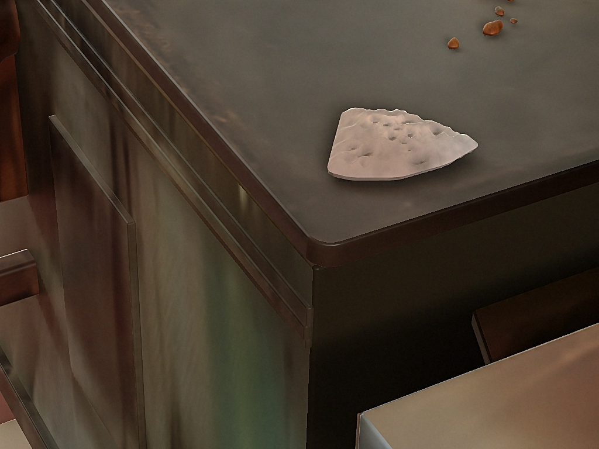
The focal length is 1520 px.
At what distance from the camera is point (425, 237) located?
59.2 cm

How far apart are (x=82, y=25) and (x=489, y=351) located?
27.0cm

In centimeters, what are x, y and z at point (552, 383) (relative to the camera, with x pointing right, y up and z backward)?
(9.1, -5.7, -54.5)

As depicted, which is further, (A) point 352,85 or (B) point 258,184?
(A) point 352,85

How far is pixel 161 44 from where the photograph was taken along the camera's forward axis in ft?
2.240

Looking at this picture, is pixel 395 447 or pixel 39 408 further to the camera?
pixel 39 408

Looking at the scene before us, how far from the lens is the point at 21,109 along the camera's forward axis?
0.895 meters

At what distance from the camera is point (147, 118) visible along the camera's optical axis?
2.279ft

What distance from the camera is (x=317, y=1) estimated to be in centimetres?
71.8

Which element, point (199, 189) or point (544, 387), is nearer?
point (544, 387)

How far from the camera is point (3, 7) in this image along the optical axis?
842mm

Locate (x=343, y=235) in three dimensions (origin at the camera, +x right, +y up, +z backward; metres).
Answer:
(0.016, -0.004, -0.574)

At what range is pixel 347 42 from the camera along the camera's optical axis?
2.258 feet

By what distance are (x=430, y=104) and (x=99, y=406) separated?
35.2 cm

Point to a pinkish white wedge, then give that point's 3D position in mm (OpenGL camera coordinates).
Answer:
[375,148], at (30, 30, -604)

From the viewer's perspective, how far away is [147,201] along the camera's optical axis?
2.404ft

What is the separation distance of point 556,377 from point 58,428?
1.849 ft

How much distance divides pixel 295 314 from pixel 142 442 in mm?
280
